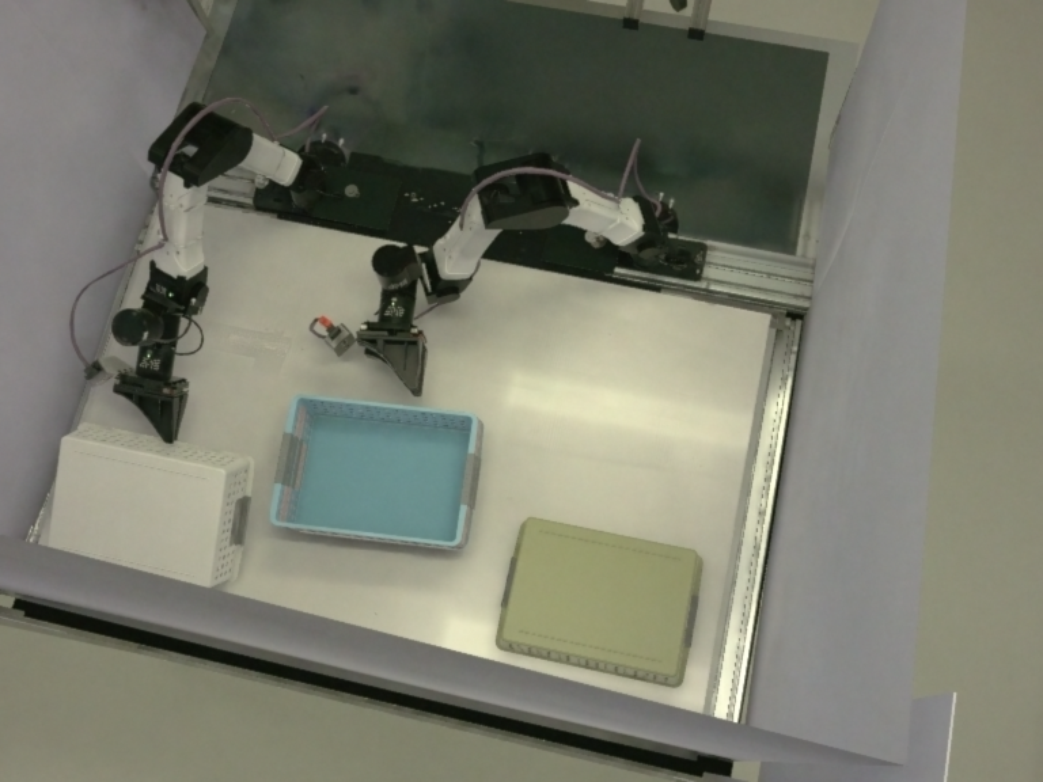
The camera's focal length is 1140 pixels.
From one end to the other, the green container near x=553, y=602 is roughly 30 cm.
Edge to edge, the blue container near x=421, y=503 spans 21 cm.
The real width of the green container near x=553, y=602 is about 22 cm.
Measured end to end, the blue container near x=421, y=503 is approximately 30 cm.
